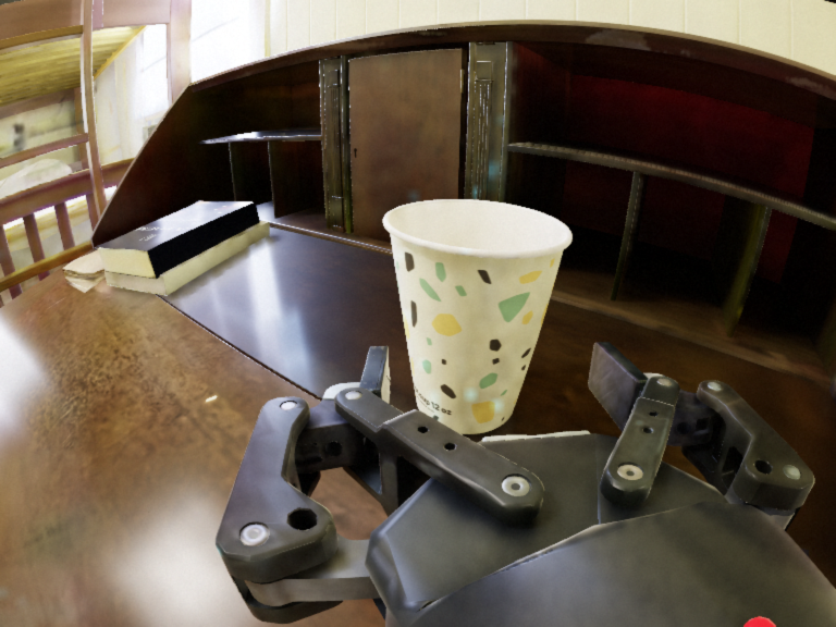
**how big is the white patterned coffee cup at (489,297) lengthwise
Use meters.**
That's around 0.122 m.

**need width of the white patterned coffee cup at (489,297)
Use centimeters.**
roughly 7.0 cm

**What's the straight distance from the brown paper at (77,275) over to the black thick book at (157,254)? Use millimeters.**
approx 225 mm

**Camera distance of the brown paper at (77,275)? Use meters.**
That's 0.423 m.

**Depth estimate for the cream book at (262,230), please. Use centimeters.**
Depth: 51.0 cm.

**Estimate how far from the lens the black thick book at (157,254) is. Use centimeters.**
Approximately 34.8 cm.

